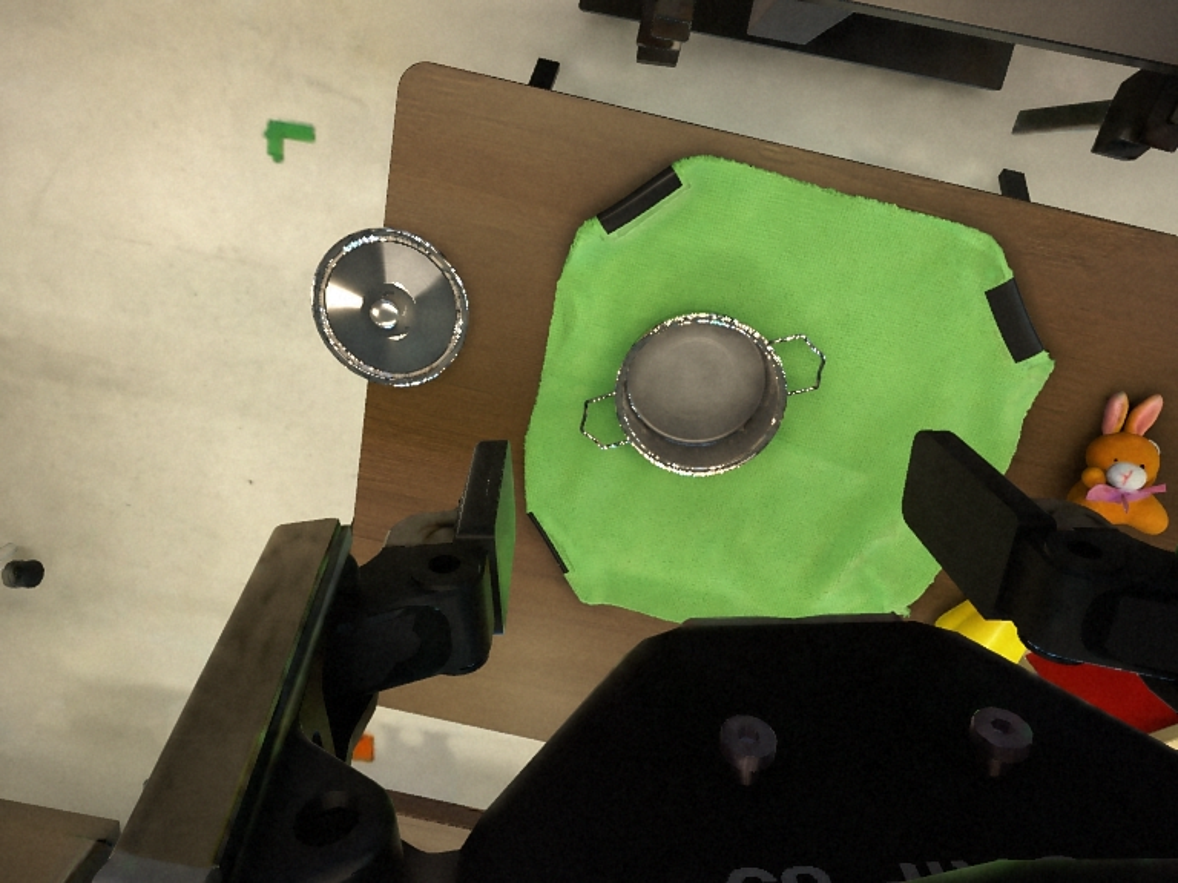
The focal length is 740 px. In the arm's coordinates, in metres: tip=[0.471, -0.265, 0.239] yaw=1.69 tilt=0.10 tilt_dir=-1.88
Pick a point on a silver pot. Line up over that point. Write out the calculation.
Silver pot: pixel (667, 385)
Spot straight below the gripper: (666, 268)
Gap right in the image ≈ 0.004 m
Gap up in the image ≈ -0.070 m
Image right, in the arm's axes = (cos(yaw), sin(yaw)) = (cos(1.69), sin(1.69)) = (-0.119, 0.993)
Image up, in the arm's axes = (-sin(yaw), cos(yaw)) = (-0.993, -0.119)
Move = gap right · image right + gap up · image up = 0.004 · (-0.119, 0.993) + (-0.070) · (-0.993, -0.119) = (0.069, 0.012) m
New position = tip + move = (0.471, -0.265) + (0.069, 0.012) = (0.540, -0.253) m
Length of the move = √(0.069² + 0.012²) = 0.070 m
Lined up before the move (within 0.02 m)? 0.070 ≥ 0.02, so no
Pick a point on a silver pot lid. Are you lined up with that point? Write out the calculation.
Silver pot lid: pixel (404, 305)
Spot straight below the gripper: (666, 268)
Gap right in the image ≈ -0.157 m
Gap up in the image ≈ -0.023 m
Image right, in the arm's axes = (cos(yaw), sin(yaw)) = (cos(1.69), sin(1.69)) = (-0.119, 0.993)
Image up, in the arm's axes = (-sin(yaw), cos(yaw)) = (-0.993, -0.119)
Move = gap right · image right + gap up · image up = -0.157 · (-0.119, 0.993) + (-0.023) · (-0.993, -0.119) = (0.042, -0.153) m
New position = tip + move = (0.471, -0.265) + (0.042, -0.153) = (0.513, -0.418) m
Length of the move = √(0.042² + (-0.153)²) = 0.159 m
Lined up (within 0.02 m)? 0.159 ≥ 0.02, so no
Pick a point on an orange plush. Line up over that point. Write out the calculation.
Orange plush: pixel (1132, 474)
Spot straight below the gripper: (666, 268)
Gap right in the image ≈ 0.269 m
Gap up in the image ≈ -0.110 m
Image right, in the arm's axes = (cos(yaw), sin(yaw)) = (cos(1.69), sin(1.69)) = (-0.119, 0.993)
Image up, in the arm's axes = (-sin(yaw), cos(yaw)) = (-0.993, -0.119)
Move = gap right · image right + gap up · image up = 0.269 · (-0.119, 0.993) + (-0.110) · (-0.993, -0.119) = (0.077, 0.280) m
New position = tip + move = (0.471, -0.265) + (0.077, 0.280) = (0.548, 0.015) m
Length of the move = √(0.077² + 0.280²) = 0.290 m
Lined up before the move (within 0.02 m)? 0.290 ≥ 0.02, so no
